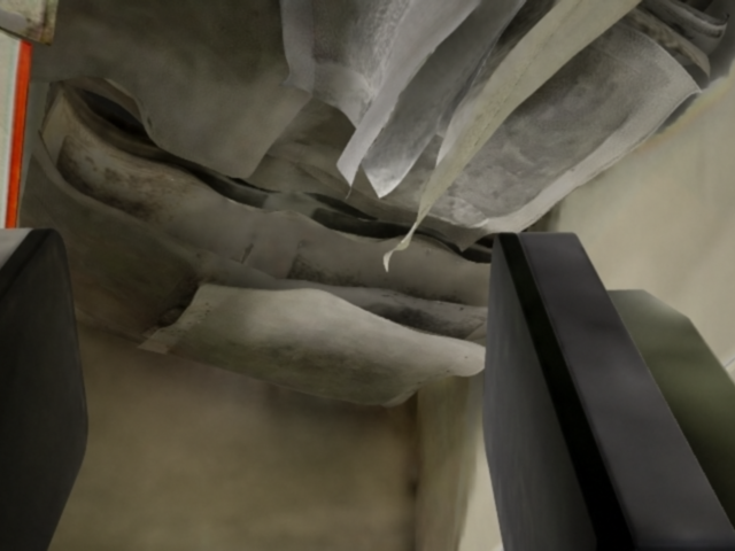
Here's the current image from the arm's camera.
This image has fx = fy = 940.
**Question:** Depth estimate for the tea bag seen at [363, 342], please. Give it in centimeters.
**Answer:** about 23.3 centimeters

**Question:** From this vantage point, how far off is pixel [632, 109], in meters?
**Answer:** about 0.184 meters

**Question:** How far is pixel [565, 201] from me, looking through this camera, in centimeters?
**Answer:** about 23.0 centimeters

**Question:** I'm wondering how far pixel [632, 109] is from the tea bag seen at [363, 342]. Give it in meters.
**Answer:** about 0.087 meters

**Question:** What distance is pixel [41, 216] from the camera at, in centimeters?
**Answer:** about 22.6 centimeters

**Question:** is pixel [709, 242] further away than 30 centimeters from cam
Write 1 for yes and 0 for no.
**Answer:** 0

